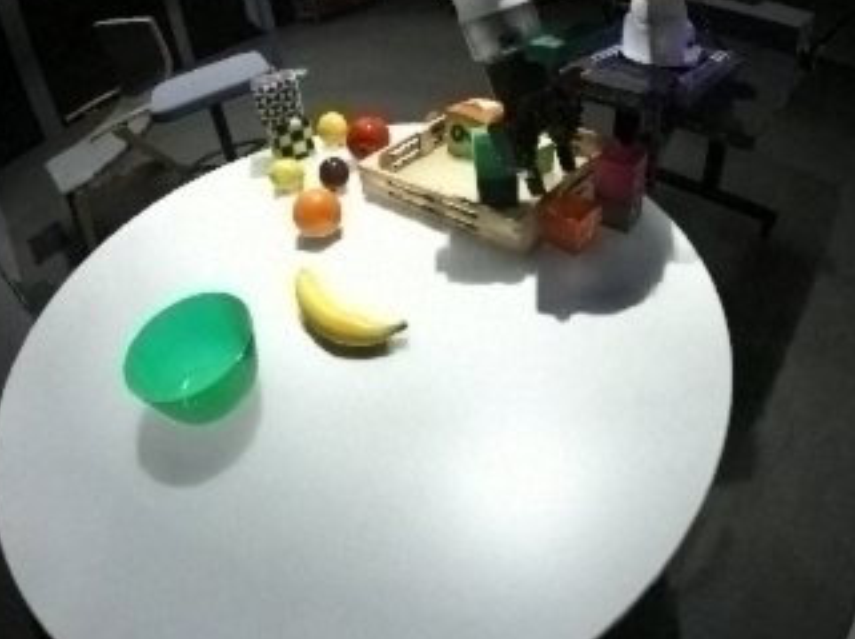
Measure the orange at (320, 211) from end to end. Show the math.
Actual size ≈ 7.1 cm
Endpoints: (292, 211), (343, 211)
Size in the image = 343 - 292 = 51 px
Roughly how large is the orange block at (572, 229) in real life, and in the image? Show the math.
Actual size ≈ 8.4 cm
Endpoints: (572, 191), (572, 254)
Size in the image = 254 - 191 = 63 px
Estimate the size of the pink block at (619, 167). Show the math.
Actual size ≈ 6.9 cm
Endpoints: (612, 198), (625, 146)
Size in the image = √((625 - 612)² + (198 - 146)²) = 54 px
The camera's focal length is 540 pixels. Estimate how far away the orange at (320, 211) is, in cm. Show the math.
Distance from the camera = focal length · actual size / size in the image = 540 · 7.1 / 51 = 75.2 cm
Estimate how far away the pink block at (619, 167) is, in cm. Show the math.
Distance from the camera = focal length · actual size / size in the image = 540 · 6.9 / 54 = 69.0 cm
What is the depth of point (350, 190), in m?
0.833
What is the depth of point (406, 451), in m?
0.481
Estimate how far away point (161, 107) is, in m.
1.481
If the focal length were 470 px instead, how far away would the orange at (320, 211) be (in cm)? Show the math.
Distance from the camera = focal length · actual size / size in the image = 470 · 7.1 / 51 = 65.4 cm
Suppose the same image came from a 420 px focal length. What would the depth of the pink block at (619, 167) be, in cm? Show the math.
Distance from the camera = focal length · actual size / size in the image = 420 · 6.9 / 54 = 53.7 cm
